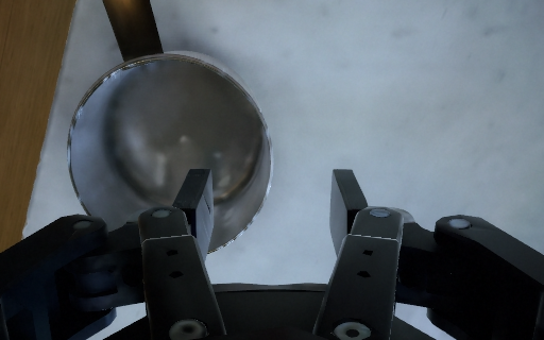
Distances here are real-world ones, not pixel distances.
The distance separating pixel (109, 277) and pixel (508, 1) is roughly 21.1cm.
The straight-line distance between pixel (374, 5) and pixel (171, 150) is 11.7cm.
The distance between the lens and pixel (109, 277) is 13.7cm.
Pixel (300, 260) and pixel (295, 224) sit about 2.1cm from each other.
Comparing pixel (259, 256) with pixel (374, 5), the object at greater depth is pixel (259, 256).
